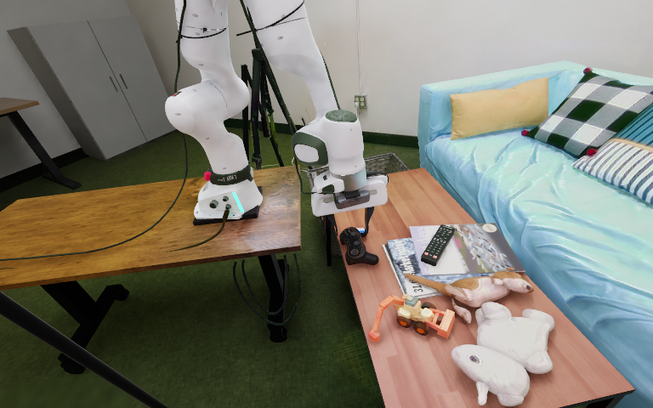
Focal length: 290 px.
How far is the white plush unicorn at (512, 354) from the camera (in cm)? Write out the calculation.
Physical size ≈ 18.5 cm
Edge pixels: (451, 352), (548, 356)
Size in the image = √((548 - 451)² + (356 - 352)²) = 97 px
Distance from the camera = focal length × physical size / size in the image = 290 × 18.5 / 97 = 55.3 cm
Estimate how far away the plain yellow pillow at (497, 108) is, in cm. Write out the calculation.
Physical size ≈ 49.6 cm
Edge pixels: (452, 116), (548, 100)
Size in the image = √((548 - 452)² + (116 - 100)²) = 97 px
Distance from the camera = focal length × physical size / size in the image = 290 × 49.6 / 97 = 148.3 cm
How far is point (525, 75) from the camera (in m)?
1.515
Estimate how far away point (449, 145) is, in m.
1.467
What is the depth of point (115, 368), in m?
1.157
